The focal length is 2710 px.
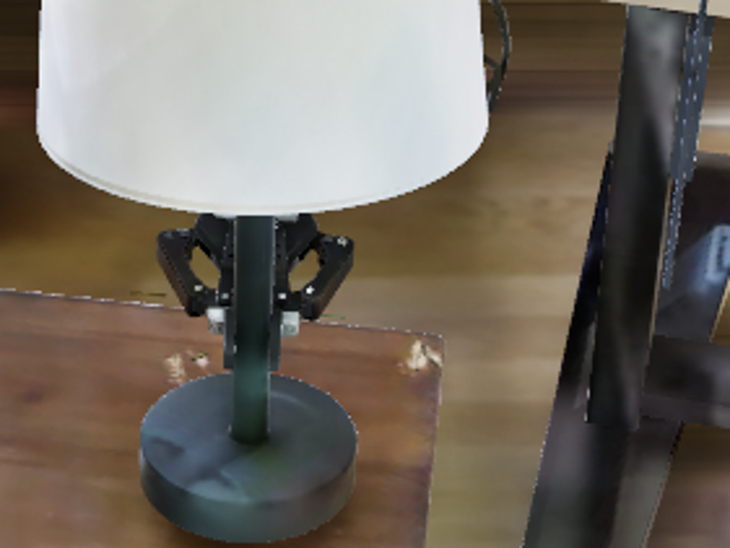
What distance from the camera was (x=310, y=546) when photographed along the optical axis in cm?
185.5

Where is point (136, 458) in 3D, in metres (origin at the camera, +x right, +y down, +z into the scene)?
(-0.160, 0.129, 1.905)

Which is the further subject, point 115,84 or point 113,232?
point 113,232

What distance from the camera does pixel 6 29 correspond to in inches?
117.67

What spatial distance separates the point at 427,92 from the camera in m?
1.611

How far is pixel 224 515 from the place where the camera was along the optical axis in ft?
5.920

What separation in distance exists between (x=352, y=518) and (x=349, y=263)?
0.179 m

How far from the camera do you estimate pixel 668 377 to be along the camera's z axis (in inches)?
97.71

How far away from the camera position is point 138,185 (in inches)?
63.18

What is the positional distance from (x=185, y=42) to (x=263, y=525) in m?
0.394

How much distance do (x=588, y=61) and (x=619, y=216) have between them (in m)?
0.699

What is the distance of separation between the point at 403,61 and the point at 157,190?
0.164 m

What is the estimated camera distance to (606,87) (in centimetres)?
295.6

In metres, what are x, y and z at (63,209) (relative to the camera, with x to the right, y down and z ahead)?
(-0.310, -0.067, 2.796)

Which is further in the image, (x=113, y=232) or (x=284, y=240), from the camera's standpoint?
(x=113, y=232)

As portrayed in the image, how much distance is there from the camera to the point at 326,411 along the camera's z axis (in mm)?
1884

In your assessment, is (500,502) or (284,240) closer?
(284,240)
